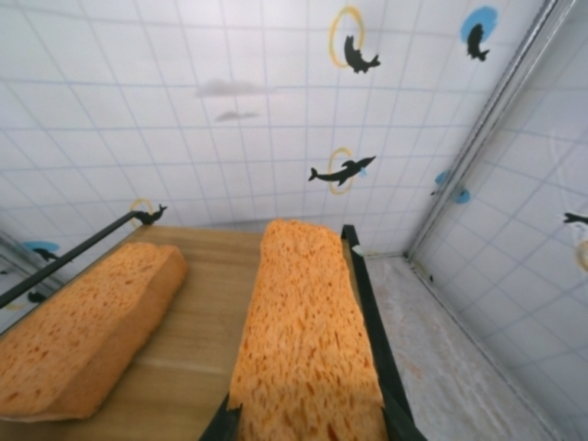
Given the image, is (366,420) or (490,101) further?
(490,101)

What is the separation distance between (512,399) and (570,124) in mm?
551

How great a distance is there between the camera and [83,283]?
0.136 metres

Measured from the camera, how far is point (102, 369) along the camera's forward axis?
0.103m

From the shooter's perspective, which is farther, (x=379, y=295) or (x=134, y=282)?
(x=379, y=295)

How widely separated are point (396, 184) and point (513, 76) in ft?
0.948

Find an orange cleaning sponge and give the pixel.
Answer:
(68, 329)

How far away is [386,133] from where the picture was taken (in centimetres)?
41.7

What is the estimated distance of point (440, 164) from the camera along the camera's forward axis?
1.599ft

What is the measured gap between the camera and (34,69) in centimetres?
27.4

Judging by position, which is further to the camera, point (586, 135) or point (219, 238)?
point (586, 135)

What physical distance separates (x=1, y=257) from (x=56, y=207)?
20.2 centimetres

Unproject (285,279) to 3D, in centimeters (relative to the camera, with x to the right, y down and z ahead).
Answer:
(-0.4, 3.0, 8.6)

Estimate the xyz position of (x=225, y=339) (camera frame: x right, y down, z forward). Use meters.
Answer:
(-0.053, 0.093, 0.133)

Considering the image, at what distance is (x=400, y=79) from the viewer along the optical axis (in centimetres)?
35.5

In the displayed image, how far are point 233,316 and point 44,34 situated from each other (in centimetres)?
49.5

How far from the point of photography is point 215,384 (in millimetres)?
113

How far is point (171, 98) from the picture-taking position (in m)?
0.321
